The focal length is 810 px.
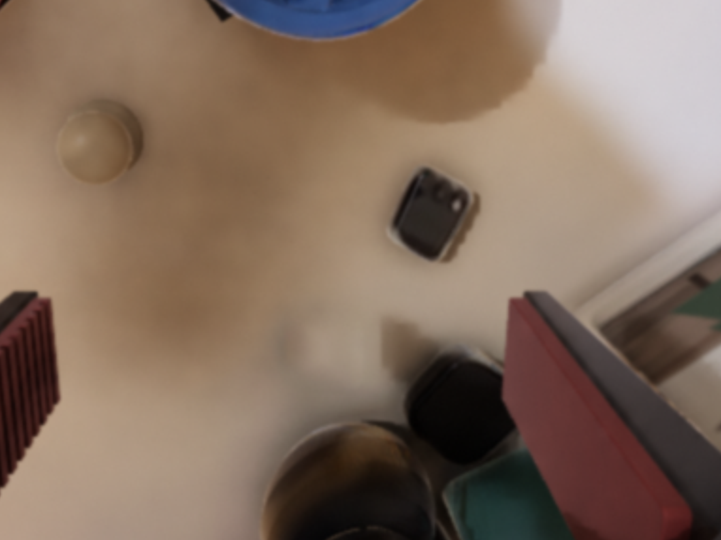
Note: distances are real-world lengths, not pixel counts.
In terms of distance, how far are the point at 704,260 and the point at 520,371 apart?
22.8 cm

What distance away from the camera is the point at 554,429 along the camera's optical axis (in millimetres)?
129

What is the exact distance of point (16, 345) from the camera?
13.2cm

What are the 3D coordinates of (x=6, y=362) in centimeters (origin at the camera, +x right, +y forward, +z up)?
(-5.8, 12.9, -1.5)

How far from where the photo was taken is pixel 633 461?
100 millimetres

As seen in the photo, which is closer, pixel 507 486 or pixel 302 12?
pixel 302 12

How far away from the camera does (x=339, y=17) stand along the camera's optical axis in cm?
21.5

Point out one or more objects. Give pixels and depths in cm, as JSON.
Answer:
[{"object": "small black case", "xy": [467, 407], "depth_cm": 34.7}, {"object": "beige round knob", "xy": [83, 145], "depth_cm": 27.1}]

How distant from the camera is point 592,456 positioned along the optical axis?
112 mm

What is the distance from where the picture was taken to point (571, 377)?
0.400 ft

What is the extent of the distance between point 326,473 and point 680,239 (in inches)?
7.08

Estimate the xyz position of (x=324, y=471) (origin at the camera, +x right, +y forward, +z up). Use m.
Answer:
(-0.014, 0.313, -0.077)

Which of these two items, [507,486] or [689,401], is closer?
[689,401]

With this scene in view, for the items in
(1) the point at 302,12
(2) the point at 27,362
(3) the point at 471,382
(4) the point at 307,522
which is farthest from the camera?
(3) the point at 471,382

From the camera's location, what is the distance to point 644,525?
0.095 m

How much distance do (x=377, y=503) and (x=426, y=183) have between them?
0.123 m

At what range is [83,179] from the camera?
10.96 inches

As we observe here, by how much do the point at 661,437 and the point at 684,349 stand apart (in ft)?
0.762
